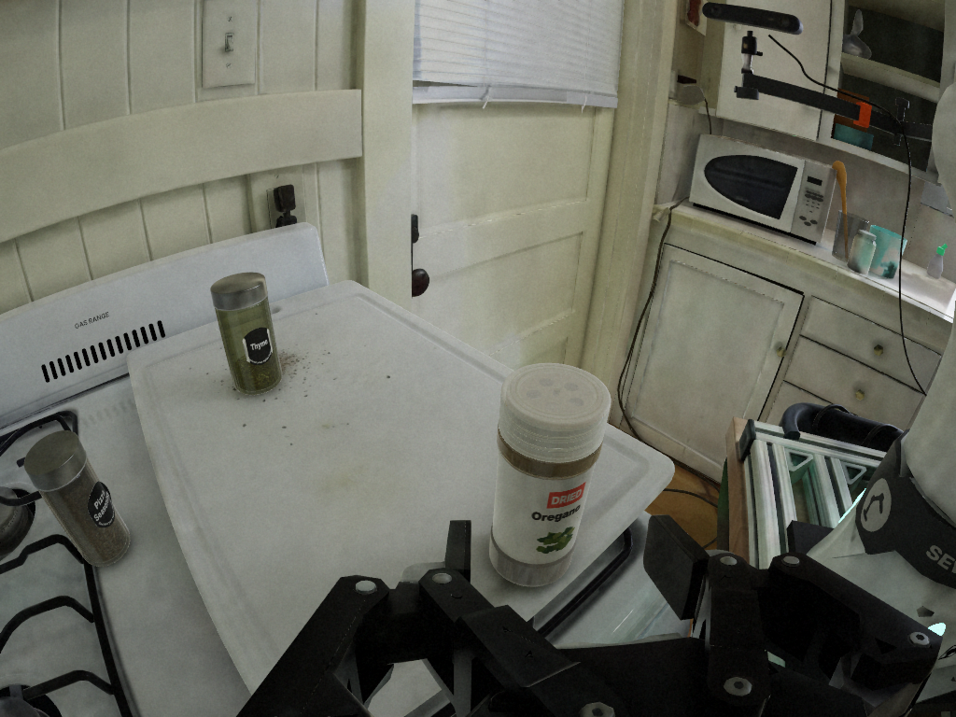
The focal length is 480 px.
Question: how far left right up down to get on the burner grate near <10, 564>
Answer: 353 mm to the left, then 83 mm down

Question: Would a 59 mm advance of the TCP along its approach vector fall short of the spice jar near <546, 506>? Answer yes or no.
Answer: no

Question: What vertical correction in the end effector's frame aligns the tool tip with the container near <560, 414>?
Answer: 41 mm up

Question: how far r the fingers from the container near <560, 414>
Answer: 44 mm

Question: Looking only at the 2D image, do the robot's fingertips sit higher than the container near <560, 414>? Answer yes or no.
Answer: no

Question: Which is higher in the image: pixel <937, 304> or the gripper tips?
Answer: pixel <937, 304>

